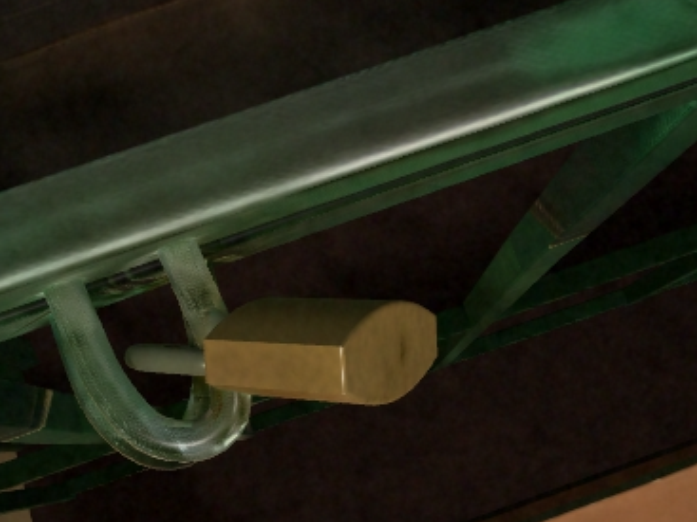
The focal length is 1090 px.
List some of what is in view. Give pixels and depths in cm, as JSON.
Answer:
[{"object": "brass padlock", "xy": [293, 331], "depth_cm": 19.0}]

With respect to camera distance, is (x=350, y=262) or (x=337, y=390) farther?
(x=350, y=262)

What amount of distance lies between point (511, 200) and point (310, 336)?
1.082 metres

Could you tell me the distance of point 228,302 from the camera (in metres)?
1.237

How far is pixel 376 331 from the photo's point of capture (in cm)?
19.1

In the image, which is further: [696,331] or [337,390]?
[696,331]

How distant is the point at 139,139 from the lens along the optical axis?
1.529 m

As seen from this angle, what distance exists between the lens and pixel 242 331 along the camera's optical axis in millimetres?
195

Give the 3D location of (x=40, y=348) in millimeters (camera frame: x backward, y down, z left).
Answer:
(-1233, 100, 352)

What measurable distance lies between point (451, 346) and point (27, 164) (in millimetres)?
856

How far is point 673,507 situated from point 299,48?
133.6 cm

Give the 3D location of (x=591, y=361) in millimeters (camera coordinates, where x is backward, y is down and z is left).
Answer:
(-1218, 112, -270)

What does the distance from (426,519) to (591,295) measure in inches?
12.21

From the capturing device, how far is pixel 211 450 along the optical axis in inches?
7.83

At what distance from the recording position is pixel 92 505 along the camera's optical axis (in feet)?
3.947

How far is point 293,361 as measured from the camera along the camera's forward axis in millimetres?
186

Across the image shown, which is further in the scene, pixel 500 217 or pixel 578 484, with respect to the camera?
pixel 500 217

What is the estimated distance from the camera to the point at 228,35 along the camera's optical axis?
61.04 inches
